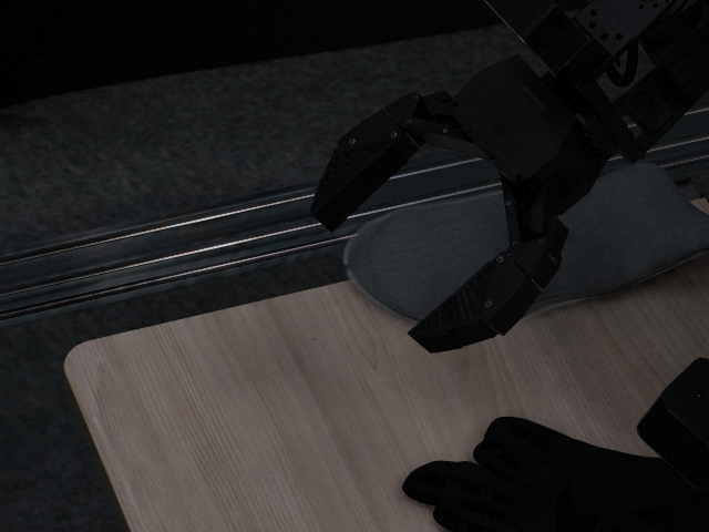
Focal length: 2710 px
How far apart are the spot at pixel column 484, row 140 and the spot at pixel column 469, row 70 in real space, point to point?
Options: 252 cm | 478 cm | 133 cm | 906 cm
133 cm
Estimate how far the spot at pixel column 33, row 57 lies from the spot at pixel column 317, row 388 in the physical scene.
Options: 28 cm | 56 cm | 231 cm | 114 cm
114 cm
Can you tell how far the spot at pixel column 469, row 70 is from the camera?
Options: 478 cm | 291 cm
291 cm
Camera distance of the spot at pixel column 484, row 140?
Options: 110 cm | 159 cm
159 cm
